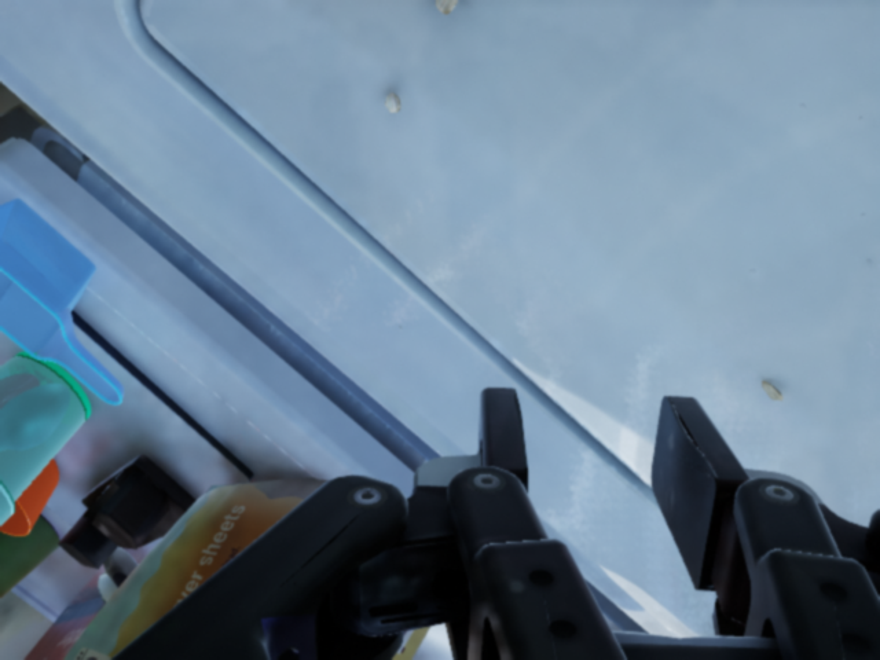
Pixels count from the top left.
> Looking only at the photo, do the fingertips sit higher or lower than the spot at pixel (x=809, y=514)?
higher
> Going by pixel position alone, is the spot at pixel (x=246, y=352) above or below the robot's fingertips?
above
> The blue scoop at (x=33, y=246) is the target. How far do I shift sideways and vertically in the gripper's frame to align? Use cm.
left: 25.7, then down: 2.6
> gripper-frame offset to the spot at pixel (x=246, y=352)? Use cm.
left: 14.9, then down: 9.3, then forward: 28.8
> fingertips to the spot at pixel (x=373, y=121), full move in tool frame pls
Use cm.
left: 5.9, then up: 5.0, then forward: 16.9
